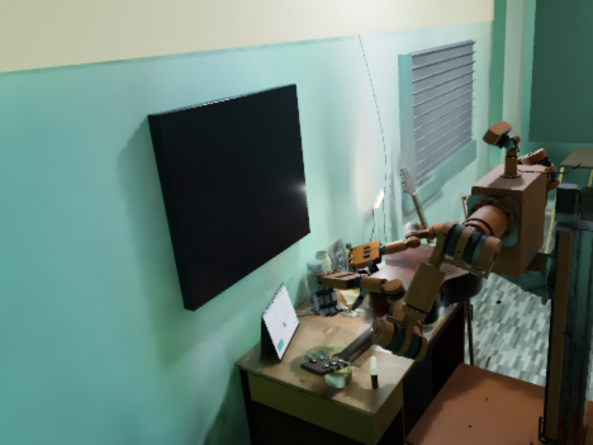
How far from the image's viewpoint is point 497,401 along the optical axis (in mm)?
2151

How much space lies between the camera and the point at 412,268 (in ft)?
7.480

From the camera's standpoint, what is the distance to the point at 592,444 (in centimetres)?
180.0

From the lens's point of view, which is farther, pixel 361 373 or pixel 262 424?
pixel 262 424

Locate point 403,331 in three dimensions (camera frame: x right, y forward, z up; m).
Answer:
(0.302, 1.460, -0.308)

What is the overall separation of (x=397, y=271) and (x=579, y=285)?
2.534 feet

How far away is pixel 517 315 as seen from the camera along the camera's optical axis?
3342 millimetres

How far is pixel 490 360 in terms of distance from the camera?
2.926m

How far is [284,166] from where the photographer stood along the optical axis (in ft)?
6.751

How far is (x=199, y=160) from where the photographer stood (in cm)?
165.8

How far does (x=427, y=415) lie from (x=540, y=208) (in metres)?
0.961

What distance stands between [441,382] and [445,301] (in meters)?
0.687

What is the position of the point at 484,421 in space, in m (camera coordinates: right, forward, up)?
(0.750, 2.052, -0.793)

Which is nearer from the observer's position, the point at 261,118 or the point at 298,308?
the point at 261,118

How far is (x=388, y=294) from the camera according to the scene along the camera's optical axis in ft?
5.756

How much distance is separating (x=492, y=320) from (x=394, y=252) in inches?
53.15

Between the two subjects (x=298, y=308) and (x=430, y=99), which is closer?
(x=298, y=308)

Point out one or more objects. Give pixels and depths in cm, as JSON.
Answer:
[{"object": "dark electric guitar", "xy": [422, 217], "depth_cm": 298.8}, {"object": "white desk calendar", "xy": [286, 322], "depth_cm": 209.1}]
